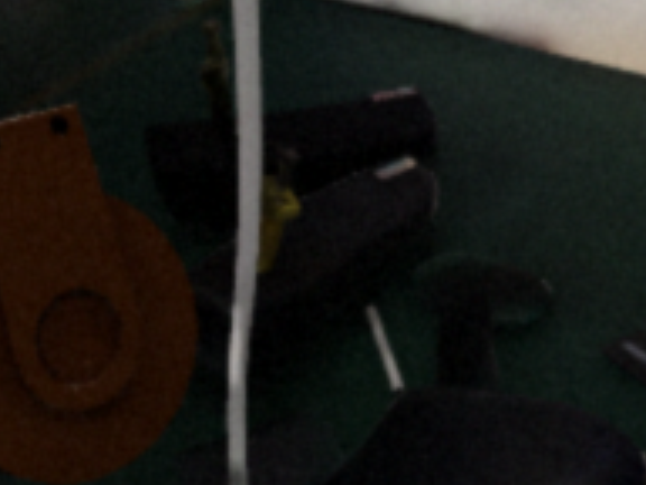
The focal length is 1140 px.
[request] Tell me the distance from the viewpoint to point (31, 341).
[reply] Its depth is about 26.4 cm.
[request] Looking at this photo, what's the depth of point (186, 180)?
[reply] Point (186, 180) sits about 72.4 cm away.
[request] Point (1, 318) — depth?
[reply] About 26.2 cm from the camera.
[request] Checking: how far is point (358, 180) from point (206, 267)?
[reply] Just about 12.7 cm.
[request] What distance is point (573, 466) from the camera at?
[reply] Somewhere near 48.4 cm.
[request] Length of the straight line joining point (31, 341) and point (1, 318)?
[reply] approx 0.9 cm
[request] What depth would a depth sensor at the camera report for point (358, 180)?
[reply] Depth: 69.3 cm.
